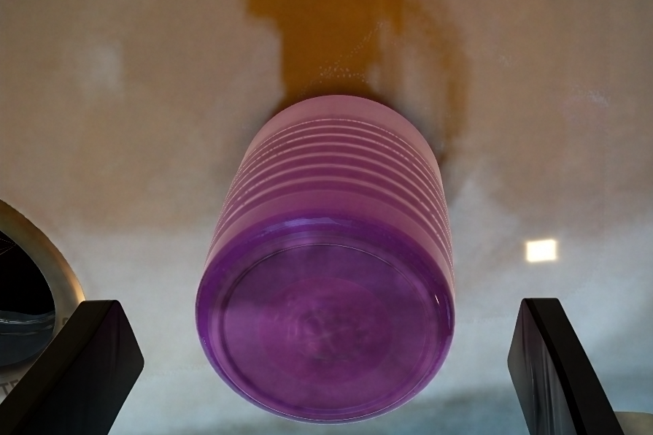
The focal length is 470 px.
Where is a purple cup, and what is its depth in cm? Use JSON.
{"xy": [334, 240], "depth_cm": 9.0}
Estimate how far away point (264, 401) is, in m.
0.108
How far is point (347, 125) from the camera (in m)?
0.130
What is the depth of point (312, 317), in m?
0.100
